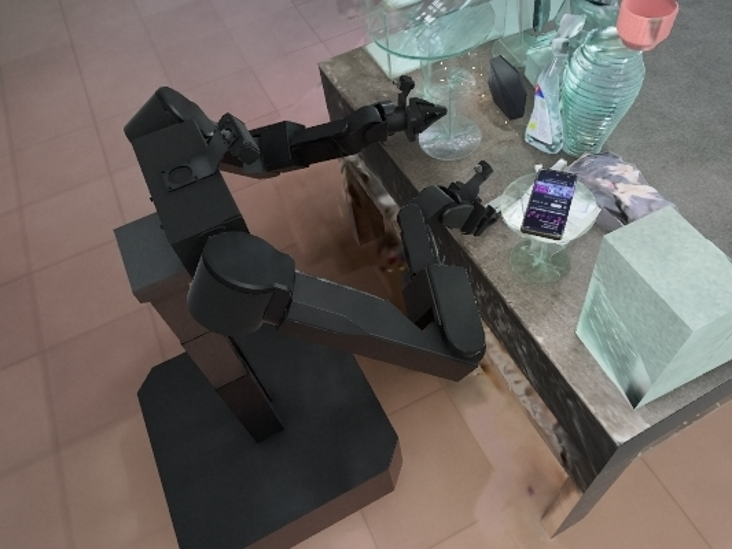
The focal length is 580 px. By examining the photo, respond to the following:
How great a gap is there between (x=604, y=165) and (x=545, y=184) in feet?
0.729

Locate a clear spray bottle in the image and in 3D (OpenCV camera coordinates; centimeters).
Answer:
(547, 111), at (39.7, -35.7, 126.2)

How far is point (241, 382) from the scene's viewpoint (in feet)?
4.330

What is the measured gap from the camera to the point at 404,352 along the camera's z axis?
0.908 meters

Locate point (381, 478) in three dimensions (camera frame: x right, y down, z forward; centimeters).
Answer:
(4.0, 53.6, 152.9)

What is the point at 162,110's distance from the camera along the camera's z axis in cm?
102.7

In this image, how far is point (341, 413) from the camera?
5.254 feet

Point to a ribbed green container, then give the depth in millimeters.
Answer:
[598,89], 1140 millimeters

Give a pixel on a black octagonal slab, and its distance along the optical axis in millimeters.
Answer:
(499, 80), 1387 millimeters

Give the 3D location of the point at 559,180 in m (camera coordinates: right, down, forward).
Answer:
(0.352, -0.171, 1.047)

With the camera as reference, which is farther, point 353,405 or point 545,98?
point 353,405

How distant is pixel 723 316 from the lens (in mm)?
745

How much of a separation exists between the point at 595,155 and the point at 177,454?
129.5cm

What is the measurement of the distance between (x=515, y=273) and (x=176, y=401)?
3.464ft

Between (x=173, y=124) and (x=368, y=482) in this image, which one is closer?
(x=173, y=124)

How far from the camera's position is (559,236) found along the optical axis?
3.194 ft

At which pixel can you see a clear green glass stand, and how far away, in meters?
(453,129), 1.378 meters

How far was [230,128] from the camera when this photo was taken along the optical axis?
915 millimetres

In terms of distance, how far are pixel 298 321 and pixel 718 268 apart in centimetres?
59.4

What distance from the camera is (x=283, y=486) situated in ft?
4.942

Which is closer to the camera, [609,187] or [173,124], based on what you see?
[173,124]

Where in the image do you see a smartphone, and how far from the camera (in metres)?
(543, 198), 1.027 metres
